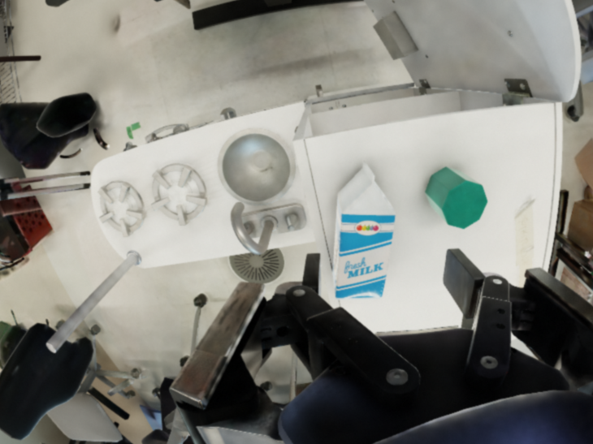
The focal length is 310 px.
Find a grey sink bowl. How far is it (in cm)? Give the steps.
Position in the image: (262, 160)
Edges: (217, 166), (295, 166)
Apparent span = 295 - 217 = 78 px
Physical span ≈ 16.4 cm
Depth = focal length * physical span / apparent span = 310 * 16.4 / 78 = 65.2 cm
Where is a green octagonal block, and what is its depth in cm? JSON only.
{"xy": [460, 212], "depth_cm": 21.8}
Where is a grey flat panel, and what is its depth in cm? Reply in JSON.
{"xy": [400, 85], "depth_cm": 65.5}
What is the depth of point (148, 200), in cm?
65.5
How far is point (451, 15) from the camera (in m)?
0.322
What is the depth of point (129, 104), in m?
0.986
